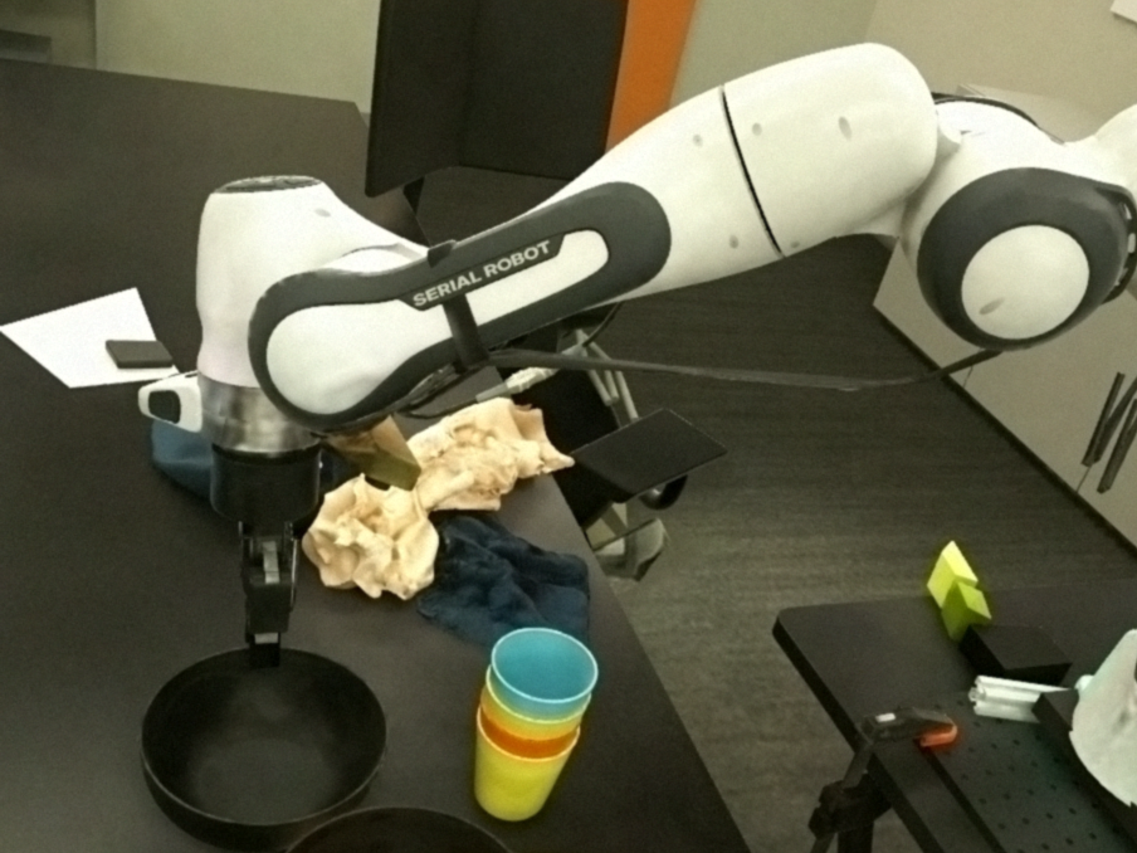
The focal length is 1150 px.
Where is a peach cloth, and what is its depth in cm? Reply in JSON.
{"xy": [477, 463], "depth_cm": 116.4}
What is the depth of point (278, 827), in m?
0.758
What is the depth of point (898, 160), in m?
0.652
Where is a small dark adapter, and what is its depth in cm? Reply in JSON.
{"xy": [140, 355], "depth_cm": 126.6}
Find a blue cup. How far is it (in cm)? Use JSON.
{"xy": [523, 678], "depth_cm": 87.8}
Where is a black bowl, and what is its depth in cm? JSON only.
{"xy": [303, 730], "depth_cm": 89.4}
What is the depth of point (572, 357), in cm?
67.7
